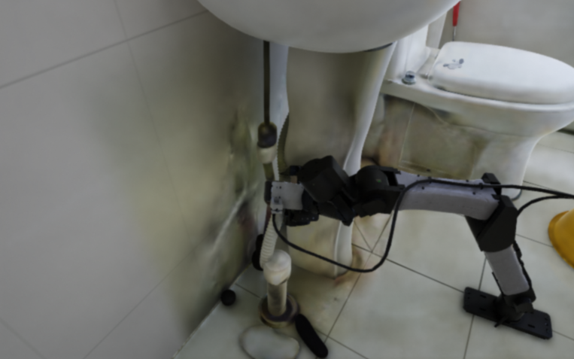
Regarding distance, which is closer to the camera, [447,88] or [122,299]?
[122,299]

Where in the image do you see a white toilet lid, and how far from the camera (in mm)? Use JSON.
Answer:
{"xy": [520, 75], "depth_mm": 983}

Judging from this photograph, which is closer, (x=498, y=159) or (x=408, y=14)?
(x=408, y=14)

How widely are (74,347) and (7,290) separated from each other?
7.10 inches

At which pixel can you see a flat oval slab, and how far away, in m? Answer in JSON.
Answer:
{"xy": [283, 346], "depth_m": 0.837}

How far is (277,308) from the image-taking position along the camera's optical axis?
868 millimetres

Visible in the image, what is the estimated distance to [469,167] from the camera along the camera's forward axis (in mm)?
1204

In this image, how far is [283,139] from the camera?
0.794 metres

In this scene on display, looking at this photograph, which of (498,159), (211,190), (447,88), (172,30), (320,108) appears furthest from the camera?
(498,159)

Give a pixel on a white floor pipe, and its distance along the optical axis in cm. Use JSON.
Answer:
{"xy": [277, 300], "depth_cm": 84.2}

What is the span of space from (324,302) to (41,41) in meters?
0.823

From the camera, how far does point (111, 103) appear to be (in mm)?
476

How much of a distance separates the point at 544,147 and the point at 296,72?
52.91 inches

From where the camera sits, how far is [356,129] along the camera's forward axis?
67.2 cm

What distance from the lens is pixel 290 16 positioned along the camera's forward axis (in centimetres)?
43.7

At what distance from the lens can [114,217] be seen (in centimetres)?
54.5

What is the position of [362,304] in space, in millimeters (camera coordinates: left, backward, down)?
(-204, -927, 335)

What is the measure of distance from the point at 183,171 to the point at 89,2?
0.312 m

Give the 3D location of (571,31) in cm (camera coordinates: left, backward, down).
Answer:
(-109.2, -132.6, -56.9)

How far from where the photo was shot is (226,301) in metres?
0.917
